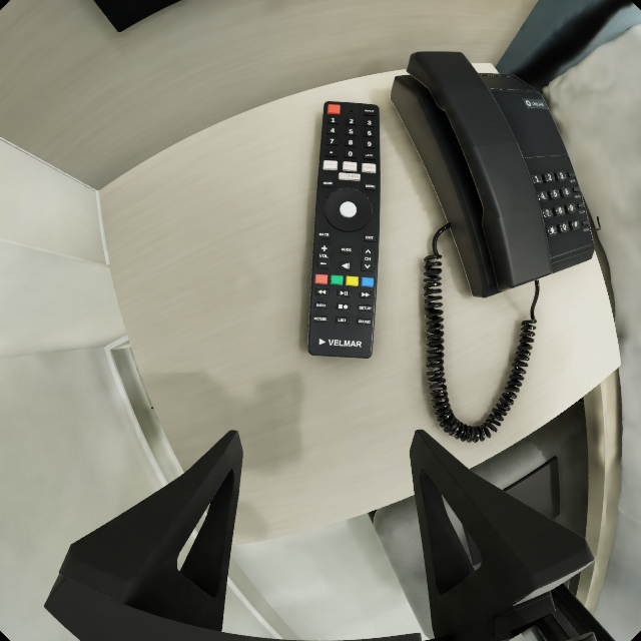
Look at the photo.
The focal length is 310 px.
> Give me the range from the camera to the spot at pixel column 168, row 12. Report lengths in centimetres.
10.1 centimetres
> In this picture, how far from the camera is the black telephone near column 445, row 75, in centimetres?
15.9 centimetres
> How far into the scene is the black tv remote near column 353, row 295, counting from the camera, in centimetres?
21.0 centimetres
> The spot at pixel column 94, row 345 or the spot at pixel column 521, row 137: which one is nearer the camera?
The spot at pixel column 521, row 137
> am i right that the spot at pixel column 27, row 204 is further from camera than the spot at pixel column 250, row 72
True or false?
False
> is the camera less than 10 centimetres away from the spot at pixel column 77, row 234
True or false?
False
